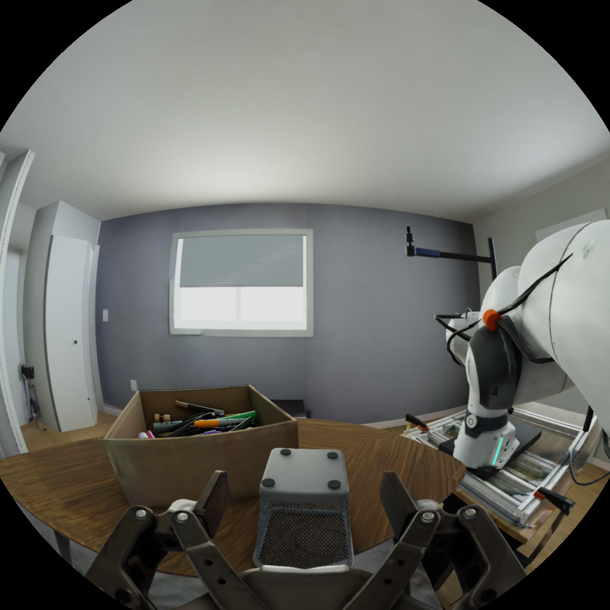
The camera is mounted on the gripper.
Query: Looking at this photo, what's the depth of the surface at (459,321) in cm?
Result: Roughly 48 cm.
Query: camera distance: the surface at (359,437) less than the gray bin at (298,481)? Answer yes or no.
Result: no
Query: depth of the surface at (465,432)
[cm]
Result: It's about 46 cm away.
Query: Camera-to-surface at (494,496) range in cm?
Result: Around 30 cm.
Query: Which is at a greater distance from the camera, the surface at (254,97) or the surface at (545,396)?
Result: The surface at (254,97) lies farther out.
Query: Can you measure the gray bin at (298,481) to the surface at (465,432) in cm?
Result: I'd say 54 cm.
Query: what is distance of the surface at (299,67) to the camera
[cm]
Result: Maybe 75 cm.
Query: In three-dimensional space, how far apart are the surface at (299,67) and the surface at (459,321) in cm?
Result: It comes to 126 cm.
